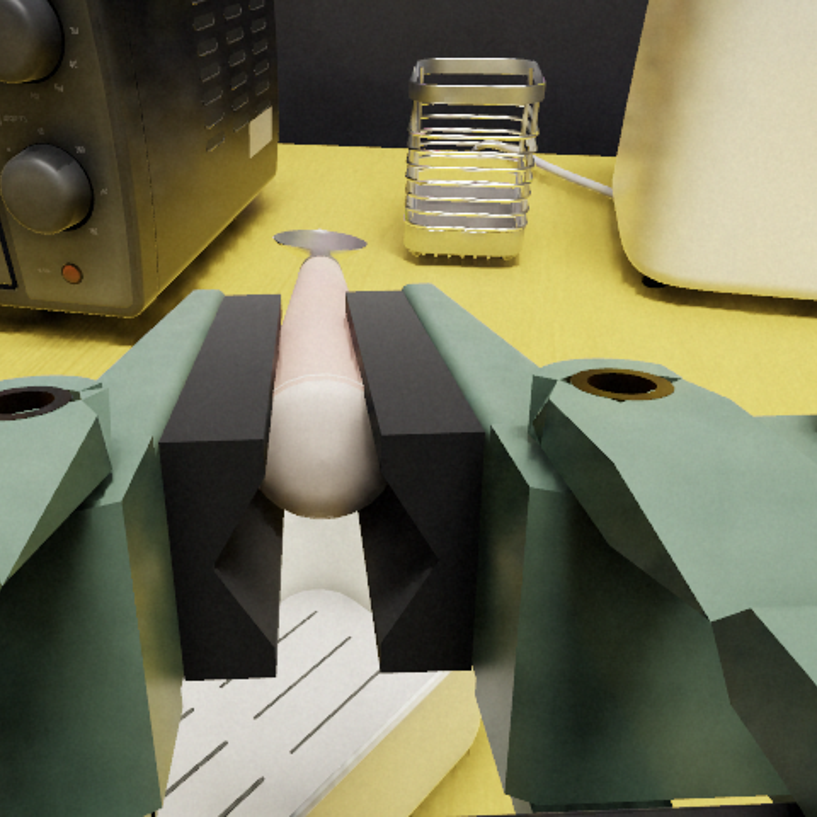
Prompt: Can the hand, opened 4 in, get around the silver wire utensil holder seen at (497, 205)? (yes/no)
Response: Yes

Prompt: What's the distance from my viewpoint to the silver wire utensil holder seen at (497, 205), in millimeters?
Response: I'd say 529 mm.

